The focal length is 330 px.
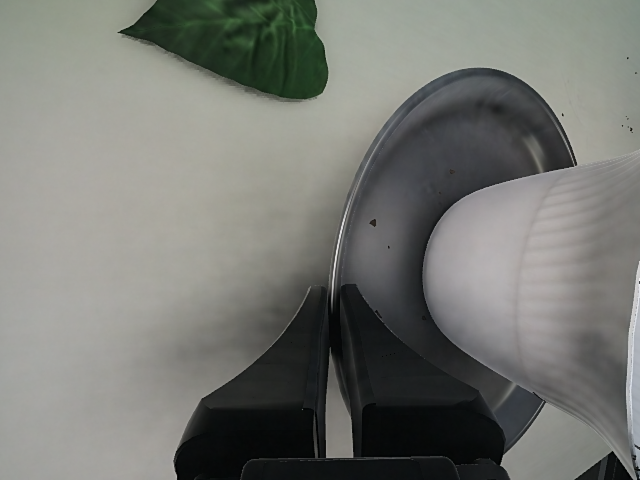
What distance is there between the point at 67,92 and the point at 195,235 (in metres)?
0.07

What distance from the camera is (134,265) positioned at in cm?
14.4

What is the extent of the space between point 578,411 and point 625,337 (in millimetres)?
43

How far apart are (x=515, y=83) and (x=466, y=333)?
4.87 inches

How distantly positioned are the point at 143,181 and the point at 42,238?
0.04 meters

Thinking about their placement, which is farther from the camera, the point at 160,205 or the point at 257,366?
the point at 160,205

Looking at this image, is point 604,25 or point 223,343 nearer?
point 223,343

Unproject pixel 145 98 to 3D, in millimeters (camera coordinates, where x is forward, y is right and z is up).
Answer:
(140, -74, 60)

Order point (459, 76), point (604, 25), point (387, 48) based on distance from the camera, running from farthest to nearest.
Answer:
point (604, 25), point (387, 48), point (459, 76)

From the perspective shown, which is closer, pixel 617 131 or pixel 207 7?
pixel 207 7

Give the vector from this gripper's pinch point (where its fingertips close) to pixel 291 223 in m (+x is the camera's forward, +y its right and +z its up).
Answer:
(0.052, -0.021, 0.034)

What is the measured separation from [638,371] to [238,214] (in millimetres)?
191

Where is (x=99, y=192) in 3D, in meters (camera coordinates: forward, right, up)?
(0.135, -0.090, 0.019)

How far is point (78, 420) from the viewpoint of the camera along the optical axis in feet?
0.46

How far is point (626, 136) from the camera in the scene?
15.46 inches

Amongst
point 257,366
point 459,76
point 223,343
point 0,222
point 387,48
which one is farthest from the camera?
point 387,48

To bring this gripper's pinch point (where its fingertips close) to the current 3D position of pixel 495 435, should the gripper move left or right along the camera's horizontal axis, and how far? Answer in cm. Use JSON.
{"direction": "right", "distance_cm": 2.4}

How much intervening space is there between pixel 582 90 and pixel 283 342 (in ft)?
1.32

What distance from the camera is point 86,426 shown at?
5.52 inches

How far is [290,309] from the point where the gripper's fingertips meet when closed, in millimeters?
62

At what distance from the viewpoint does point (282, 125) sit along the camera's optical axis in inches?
6.80

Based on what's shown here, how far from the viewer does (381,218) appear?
14.6cm

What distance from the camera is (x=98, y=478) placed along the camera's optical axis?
0.14 meters

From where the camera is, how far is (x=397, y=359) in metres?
0.07

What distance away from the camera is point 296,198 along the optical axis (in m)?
0.18

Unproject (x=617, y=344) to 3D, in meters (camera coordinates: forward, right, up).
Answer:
(0.077, 0.069, -0.024)

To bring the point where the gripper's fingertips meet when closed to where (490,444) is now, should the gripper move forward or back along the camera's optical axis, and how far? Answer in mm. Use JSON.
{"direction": "back", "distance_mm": 71}
